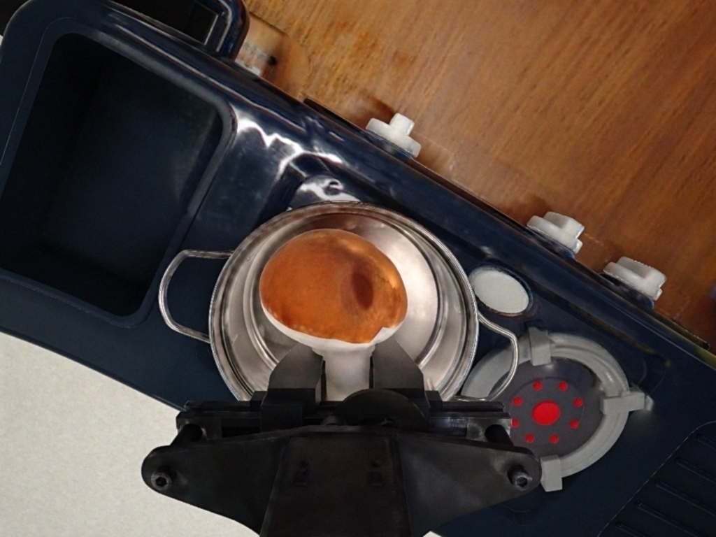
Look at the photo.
### Please compute the straight-line distance between the mushroom seen at 300,288 and the spot at pixel 475,499. Give it in cm. Digits only.
7

### What's the depth of the spot at pixel 539,370 in this frame (cm)? Digits only.
20

### From where this photo was taken, how far away is the mushroom seen at 300,288 (cm)? Digits only.
12

